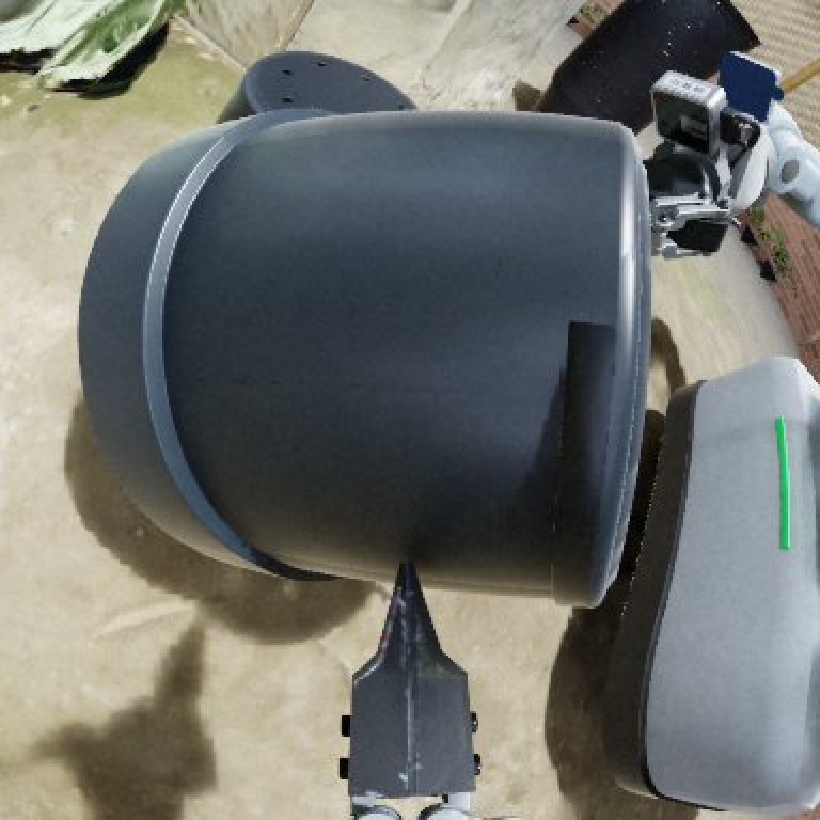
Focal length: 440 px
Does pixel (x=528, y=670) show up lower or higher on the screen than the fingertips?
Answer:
Lower.
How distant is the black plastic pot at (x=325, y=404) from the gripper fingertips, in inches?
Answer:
1.9 inches.
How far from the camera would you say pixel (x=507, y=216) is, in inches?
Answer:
3.0 inches.
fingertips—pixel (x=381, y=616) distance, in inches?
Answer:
9.8 inches.
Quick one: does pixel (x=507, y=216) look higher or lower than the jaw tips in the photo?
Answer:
Higher.
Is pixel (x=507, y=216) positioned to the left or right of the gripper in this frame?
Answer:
Right.
